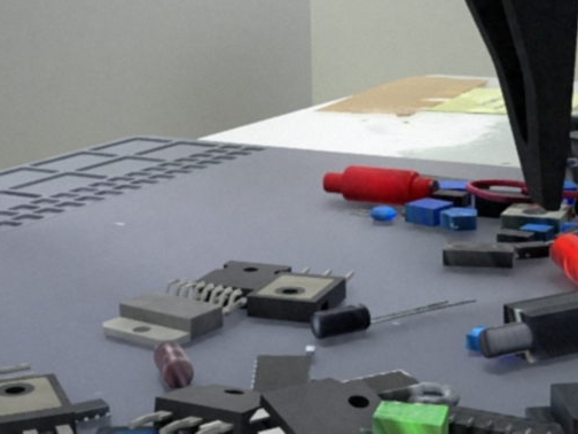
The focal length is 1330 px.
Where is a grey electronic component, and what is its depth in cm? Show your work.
Pixel: (163, 316)
Edges: (117, 337), (231, 289)
Size in pixels = √((231 − 117)² + (337 − 289)²) = 124 px
Real size ≈ 2.7 cm
Distance from the camera = focal length × real size ÷ size in pixels = 1330 × 2.7 ÷ 124 = 29.0 cm
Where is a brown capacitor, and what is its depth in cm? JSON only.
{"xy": [174, 376], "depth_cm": 24.3}
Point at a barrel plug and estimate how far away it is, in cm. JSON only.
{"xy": [555, 318], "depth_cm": 25.4}
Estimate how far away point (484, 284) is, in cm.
30.9
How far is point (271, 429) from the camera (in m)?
0.213
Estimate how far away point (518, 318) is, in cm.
25.5
